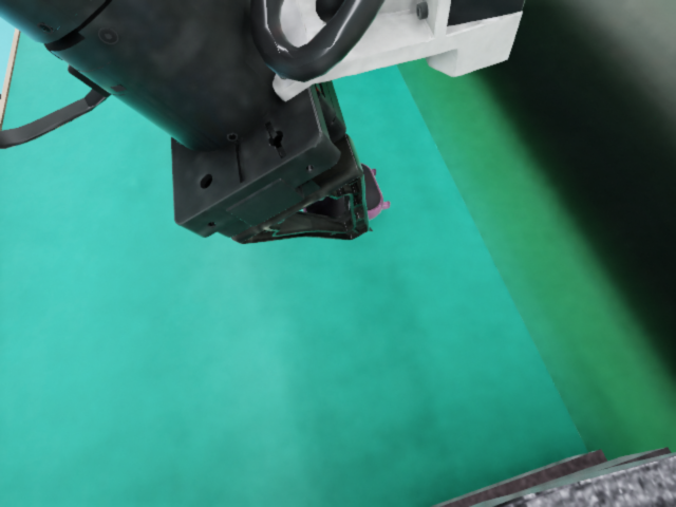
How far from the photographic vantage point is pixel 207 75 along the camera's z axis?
134 millimetres

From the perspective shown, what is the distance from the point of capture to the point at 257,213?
0.159 meters

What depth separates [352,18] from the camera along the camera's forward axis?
0.120 meters

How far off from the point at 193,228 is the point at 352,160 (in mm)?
64

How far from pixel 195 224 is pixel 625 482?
161mm

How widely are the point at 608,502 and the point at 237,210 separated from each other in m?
0.148

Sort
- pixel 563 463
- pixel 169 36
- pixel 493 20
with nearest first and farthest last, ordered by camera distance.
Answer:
pixel 169 36, pixel 493 20, pixel 563 463

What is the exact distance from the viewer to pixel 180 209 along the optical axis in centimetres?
15.9

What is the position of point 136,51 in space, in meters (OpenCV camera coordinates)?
(-0.055, -0.056, 0.121)

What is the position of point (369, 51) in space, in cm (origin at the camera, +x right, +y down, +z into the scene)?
(1.0, -6.7, 14.6)

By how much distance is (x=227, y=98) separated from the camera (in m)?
0.143

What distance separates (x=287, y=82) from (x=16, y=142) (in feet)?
0.306

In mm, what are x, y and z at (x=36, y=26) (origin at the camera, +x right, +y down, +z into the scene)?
(-78, -58, 114)

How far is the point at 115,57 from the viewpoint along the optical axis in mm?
122

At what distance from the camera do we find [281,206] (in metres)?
0.158

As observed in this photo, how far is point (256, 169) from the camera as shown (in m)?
0.146

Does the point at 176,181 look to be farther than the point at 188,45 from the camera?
Yes

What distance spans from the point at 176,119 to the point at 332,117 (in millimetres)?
54

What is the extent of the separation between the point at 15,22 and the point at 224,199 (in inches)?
2.78

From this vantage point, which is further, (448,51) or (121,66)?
(448,51)

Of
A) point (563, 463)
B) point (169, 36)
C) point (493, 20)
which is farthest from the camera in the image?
point (563, 463)

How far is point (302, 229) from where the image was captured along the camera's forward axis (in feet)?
0.686

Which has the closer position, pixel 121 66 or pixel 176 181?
pixel 121 66
